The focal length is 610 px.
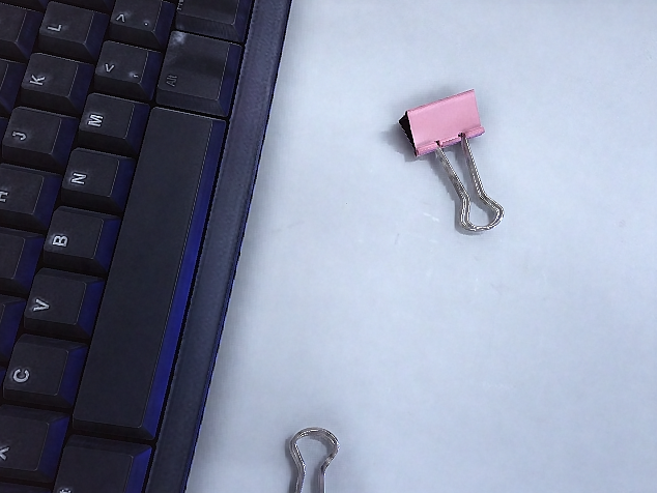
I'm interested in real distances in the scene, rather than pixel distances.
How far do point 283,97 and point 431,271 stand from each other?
81mm

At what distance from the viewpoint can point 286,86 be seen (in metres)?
0.221

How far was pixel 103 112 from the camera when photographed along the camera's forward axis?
7.31 inches

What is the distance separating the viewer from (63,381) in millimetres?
164

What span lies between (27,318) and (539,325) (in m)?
0.155

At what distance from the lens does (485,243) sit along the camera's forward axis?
8.19 inches

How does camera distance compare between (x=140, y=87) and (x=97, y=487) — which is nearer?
(x=97, y=487)

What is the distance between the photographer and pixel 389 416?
19.0 centimetres

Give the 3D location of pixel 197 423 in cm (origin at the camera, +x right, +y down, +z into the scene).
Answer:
(-3.7, 5.0, 17.3)

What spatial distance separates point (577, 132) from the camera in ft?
0.730

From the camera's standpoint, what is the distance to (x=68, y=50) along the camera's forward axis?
192 mm

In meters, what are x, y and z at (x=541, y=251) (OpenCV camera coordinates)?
(0.072, 0.002, 0.208)

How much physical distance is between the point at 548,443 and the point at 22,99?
0.192m

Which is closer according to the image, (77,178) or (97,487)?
(97,487)

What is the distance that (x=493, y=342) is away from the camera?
19.8 centimetres

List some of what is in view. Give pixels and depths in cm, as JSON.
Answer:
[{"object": "pink clip", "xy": [424, 118], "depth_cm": 21.0}]

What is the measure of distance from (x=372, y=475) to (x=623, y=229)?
11.9cm

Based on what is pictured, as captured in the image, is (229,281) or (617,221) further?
(617,221)
